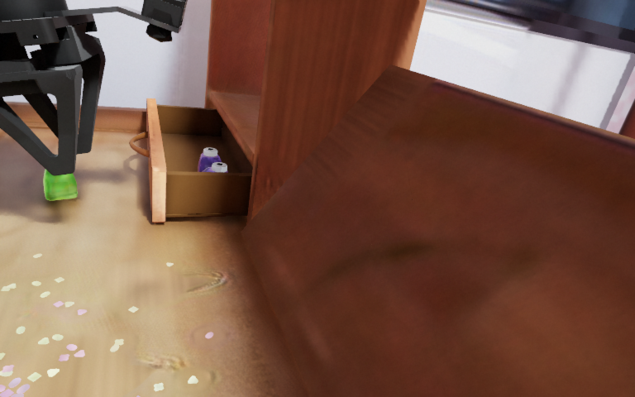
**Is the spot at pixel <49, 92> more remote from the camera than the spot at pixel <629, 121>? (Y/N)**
N

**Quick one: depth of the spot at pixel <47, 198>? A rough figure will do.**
about 38 cm

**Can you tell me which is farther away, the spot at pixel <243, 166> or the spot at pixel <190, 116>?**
the spot at pixel <190, 116>

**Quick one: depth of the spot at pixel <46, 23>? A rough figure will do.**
about 23 cm

